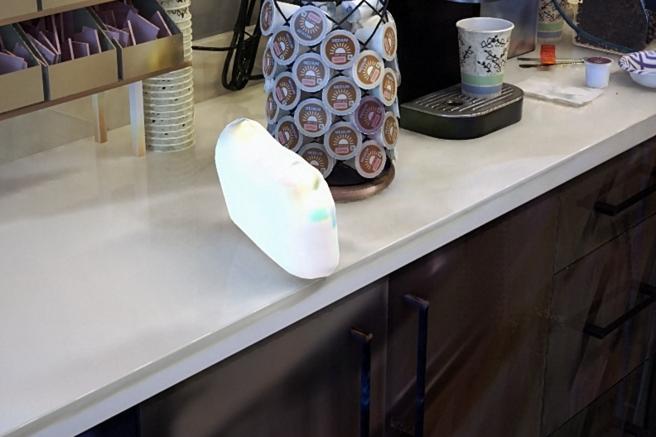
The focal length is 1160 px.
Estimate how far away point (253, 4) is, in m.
1.959
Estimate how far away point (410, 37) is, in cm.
179.2
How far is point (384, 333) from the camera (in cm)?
148.2
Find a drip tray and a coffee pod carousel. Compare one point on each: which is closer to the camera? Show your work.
Drip tray: pixel (460, 107), depth: about 179.3 cm
Coffee pod carousel: pixel (326, 76), depth: about 149.6 cm
Compare the depths: 149.6 < 179.3
Closer: coffee pod carousel
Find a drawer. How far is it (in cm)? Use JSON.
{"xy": [592, 348], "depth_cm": 194.5}
